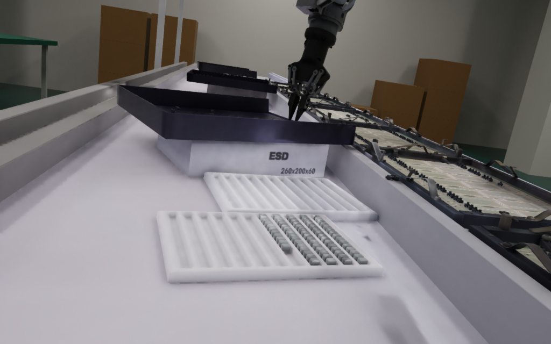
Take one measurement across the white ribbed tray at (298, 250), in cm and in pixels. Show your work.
Real span ~ 21.5 cm
Edge pixels: (161, 246), (359, 246)
Apparent span = 359 - 161 = 198 px
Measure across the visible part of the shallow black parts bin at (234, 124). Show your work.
Real span ~ 42.0 cm
Edge pixels: (124, 110), (355, 131)
Apparent span = sqrt((355 - 124)**2 + (131 - 110)**2) = 232 px
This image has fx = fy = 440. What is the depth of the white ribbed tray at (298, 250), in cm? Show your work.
Distance from the camera = focal length * real span / apparent span = 440 * 21.5 / 198 = 47.8 cm
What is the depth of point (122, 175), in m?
0.646
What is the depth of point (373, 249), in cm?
51.6
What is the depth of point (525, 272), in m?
0.361
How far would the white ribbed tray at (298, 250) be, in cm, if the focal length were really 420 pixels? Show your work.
Distance from the camera = focal length * real span / apparent span = 420 * 21.5 / 198 = 45.6 cm
